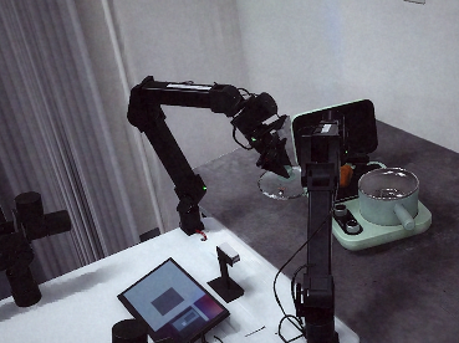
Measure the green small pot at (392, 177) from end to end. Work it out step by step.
True span: about 14.8 cm
Edge pixels: (359, 198), (417, 198)
Span in pixels = 417 - 359 = 58 px
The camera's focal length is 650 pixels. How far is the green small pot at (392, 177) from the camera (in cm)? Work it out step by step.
Distance from the camera = focal length * true span / span in pixels = 650 * 14.8 / 58 = 165.9 cm
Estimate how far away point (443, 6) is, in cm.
190.8
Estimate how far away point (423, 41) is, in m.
2.029
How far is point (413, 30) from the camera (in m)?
2.045
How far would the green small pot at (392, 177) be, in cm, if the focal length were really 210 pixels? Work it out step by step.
Distance from the camera = focal length * true span / span in pixels = 210 * 14.8 / 58 = 53.6 cm
